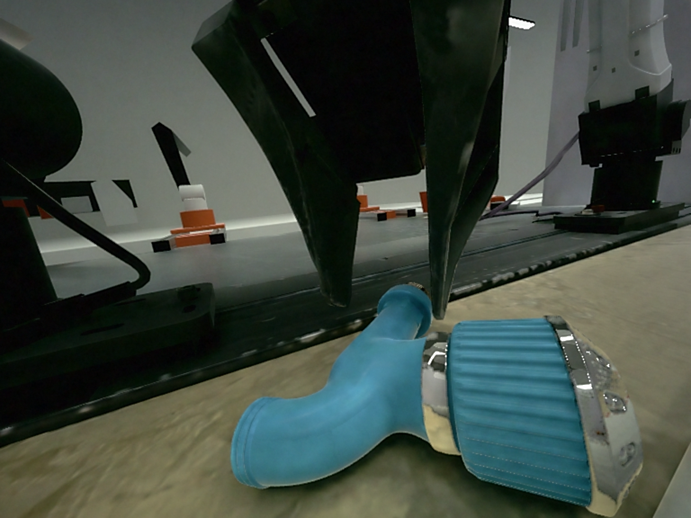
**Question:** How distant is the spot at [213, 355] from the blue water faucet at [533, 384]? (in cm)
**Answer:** 12.8 centimetres

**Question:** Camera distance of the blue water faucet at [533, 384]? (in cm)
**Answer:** 5.1 centimetres

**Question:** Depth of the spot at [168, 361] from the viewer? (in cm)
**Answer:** 12.2 centimetres

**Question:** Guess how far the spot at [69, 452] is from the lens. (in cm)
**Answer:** 8.5 centimetres

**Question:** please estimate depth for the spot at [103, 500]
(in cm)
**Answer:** 6.9 centimetres

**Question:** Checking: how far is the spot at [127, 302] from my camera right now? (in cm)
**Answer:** 15.7 centimetres

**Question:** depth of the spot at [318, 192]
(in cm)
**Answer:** 11.9 centimetres

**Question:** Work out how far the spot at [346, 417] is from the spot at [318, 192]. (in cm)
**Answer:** 9.0 centimetres

